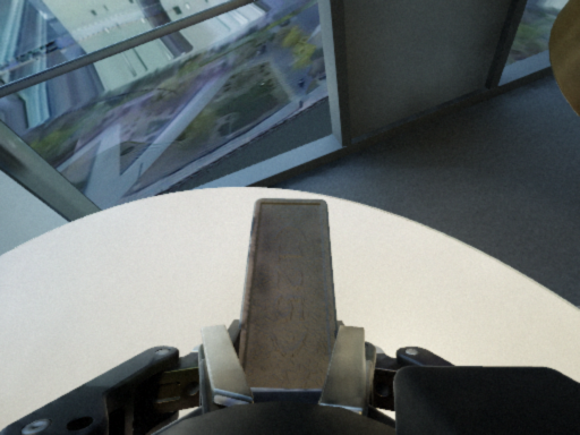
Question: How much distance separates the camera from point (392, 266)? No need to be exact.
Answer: 0.29 m

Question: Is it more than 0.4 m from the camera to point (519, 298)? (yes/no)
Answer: no

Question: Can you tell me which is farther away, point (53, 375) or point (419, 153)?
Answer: point (419, 153)

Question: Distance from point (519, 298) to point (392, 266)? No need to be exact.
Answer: 0.10 m

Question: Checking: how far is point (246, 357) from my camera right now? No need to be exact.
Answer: 0.15 m

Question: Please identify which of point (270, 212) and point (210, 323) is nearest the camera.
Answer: point (270, 212)

